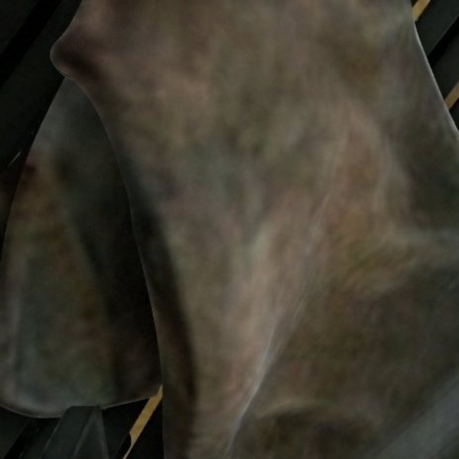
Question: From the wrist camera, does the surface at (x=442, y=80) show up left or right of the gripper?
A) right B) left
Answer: A

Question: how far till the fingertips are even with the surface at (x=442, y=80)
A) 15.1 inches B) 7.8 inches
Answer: B

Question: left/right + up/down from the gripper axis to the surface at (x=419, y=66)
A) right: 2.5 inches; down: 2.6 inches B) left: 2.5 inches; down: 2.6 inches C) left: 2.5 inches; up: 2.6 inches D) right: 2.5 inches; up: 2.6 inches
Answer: D

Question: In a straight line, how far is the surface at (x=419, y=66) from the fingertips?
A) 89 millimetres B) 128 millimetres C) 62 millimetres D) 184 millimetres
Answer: D

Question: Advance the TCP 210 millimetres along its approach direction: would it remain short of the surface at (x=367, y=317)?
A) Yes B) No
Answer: B

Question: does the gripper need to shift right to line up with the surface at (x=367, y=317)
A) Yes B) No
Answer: A

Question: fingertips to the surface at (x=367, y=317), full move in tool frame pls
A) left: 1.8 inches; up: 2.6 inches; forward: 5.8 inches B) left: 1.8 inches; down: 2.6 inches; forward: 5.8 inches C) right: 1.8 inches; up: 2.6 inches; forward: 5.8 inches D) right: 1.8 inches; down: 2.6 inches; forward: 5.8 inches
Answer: D

